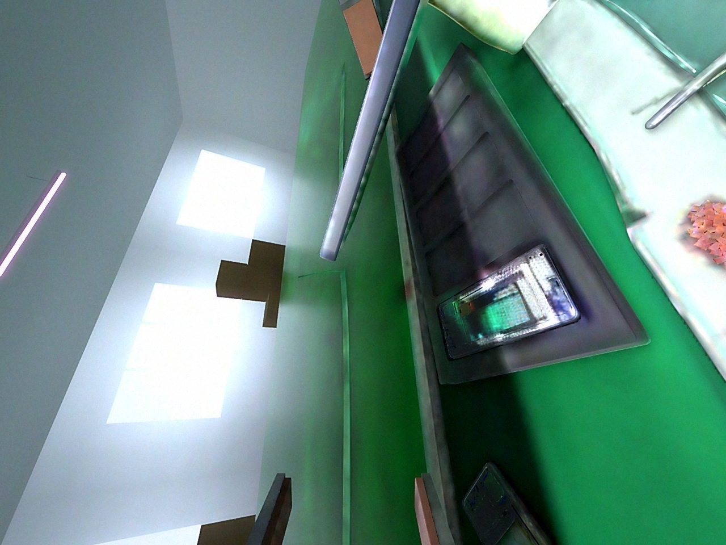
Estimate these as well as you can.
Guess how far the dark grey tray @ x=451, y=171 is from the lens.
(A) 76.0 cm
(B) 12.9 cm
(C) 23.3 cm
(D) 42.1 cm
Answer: D
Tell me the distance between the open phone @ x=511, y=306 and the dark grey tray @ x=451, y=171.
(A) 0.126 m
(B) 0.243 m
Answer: B
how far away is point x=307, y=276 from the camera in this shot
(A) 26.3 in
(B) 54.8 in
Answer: B
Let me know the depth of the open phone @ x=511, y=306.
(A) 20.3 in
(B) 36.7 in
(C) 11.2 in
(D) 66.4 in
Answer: C
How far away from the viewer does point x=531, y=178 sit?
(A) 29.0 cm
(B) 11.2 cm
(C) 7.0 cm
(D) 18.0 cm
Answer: A
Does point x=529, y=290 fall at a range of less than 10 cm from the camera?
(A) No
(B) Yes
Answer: A
